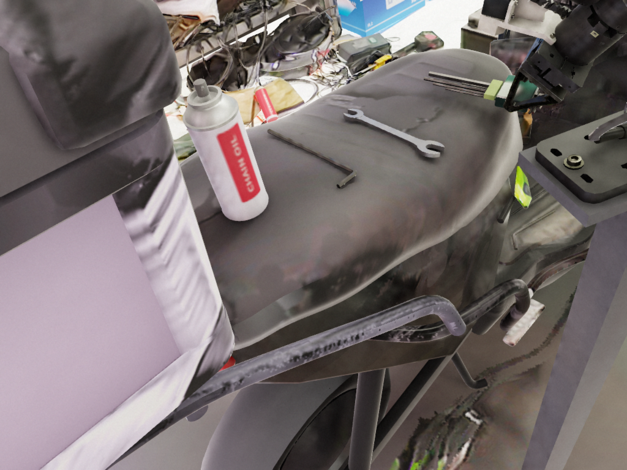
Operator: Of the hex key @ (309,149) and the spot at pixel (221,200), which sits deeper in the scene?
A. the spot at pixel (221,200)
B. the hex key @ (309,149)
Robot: B. the hex key @ (309,149)
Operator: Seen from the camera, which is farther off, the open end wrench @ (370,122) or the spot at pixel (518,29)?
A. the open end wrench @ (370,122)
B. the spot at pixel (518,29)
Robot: A. the open end wrench @ (370,122)
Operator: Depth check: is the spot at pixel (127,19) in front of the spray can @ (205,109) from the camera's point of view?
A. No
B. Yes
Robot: B. Yes
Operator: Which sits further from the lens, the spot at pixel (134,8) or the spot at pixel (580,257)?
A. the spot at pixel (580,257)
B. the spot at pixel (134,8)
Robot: A. the spot at pixel (580,257)
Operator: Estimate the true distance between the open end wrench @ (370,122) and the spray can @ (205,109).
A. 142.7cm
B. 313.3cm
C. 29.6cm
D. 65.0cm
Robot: C. 29.6cm
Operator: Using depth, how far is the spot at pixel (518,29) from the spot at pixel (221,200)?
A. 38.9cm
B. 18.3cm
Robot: A. 38.9cm
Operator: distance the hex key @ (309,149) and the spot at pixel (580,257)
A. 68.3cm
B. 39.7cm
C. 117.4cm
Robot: A. 68.3cm
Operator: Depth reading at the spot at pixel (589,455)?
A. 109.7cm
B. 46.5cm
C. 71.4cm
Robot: A. 109.7cm
